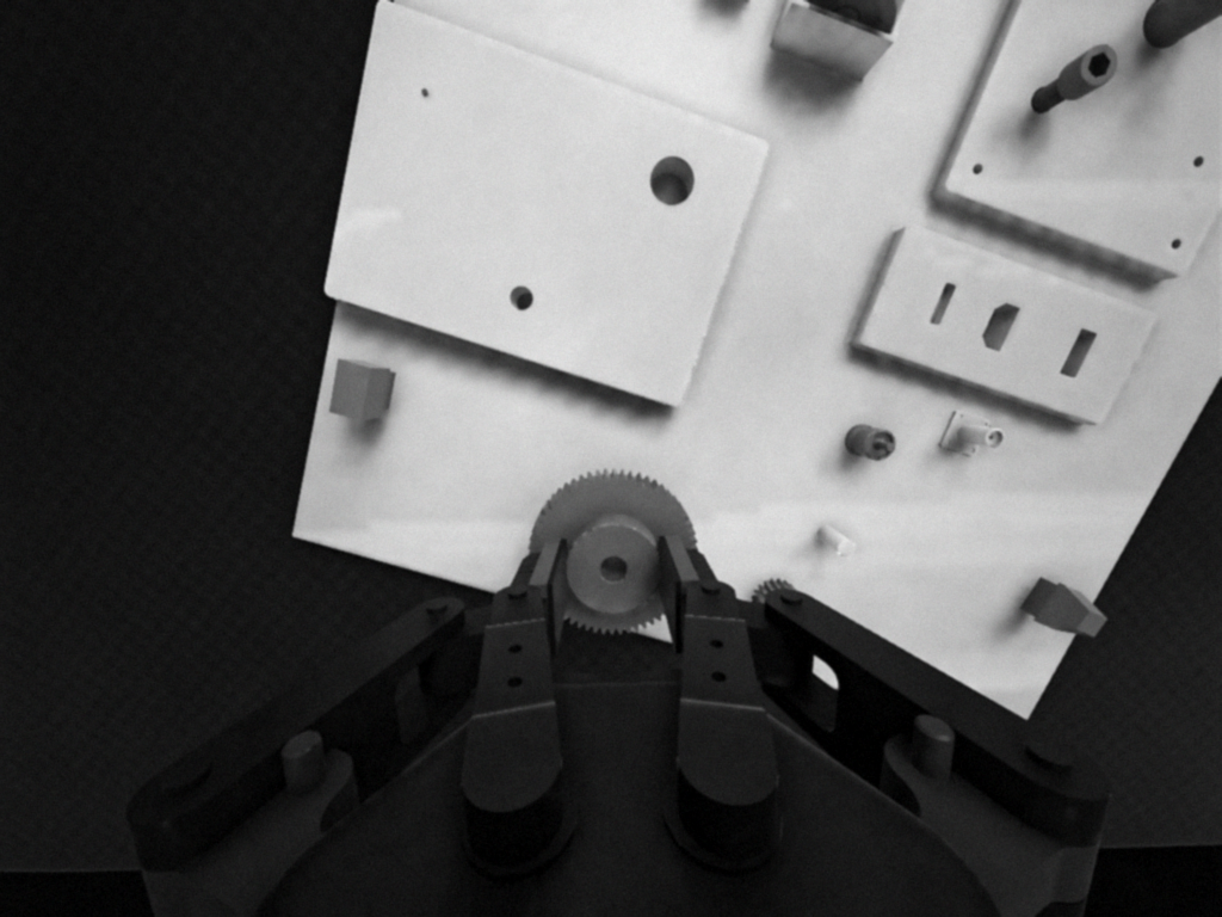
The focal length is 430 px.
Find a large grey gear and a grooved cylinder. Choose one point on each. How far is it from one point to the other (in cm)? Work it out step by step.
Large grey gear: at (628, 514), depth ≈ 15.6 cm
Grooved cylinder: at (864, 445), depth ≈ 18.4 cm
Gap in the image plane ≈ 10.5 cm
Depth gap = 18.4 - 15.6 = 2.8 cm
Total distance = sqrt(gap in the image plane^2 + depth gap^2) = sqrt(10.5^2 + 2.8^2) = 10.9 cm
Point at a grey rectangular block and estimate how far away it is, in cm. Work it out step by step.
Pixel: (352, 394)
Edge pixels: (357, 420), (367, 361)
Size in pixels = sqrt((367 - 357)^2 + (420 - 361)^2) = 60 px
Actual size ≈ 2.5 cm
Depth = focal length * actual size / size in pixels = 430 * 2.5 / 60 = 17.9 cm
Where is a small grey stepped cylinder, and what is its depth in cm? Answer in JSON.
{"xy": [1099, 57], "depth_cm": 14.9}
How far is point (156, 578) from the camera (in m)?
0.214
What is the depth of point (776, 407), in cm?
19.6
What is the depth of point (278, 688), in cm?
22.6
